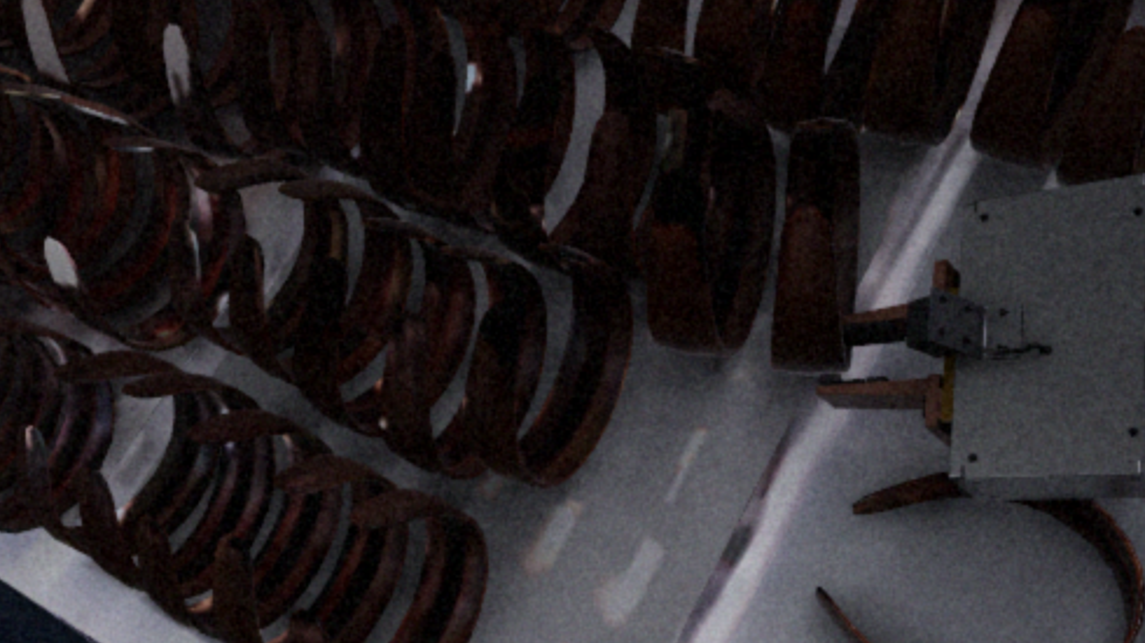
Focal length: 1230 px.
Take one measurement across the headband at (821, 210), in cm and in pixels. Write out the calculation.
True span ≈ 13.6 cm
Edges: (809, 376), (829, 119)
Span in the image = sqrt((829 - 809)^2 + (376 - 119)^2) = 258 px
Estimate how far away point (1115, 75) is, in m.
0.616
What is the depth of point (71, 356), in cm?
81.5
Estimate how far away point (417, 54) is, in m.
0.875
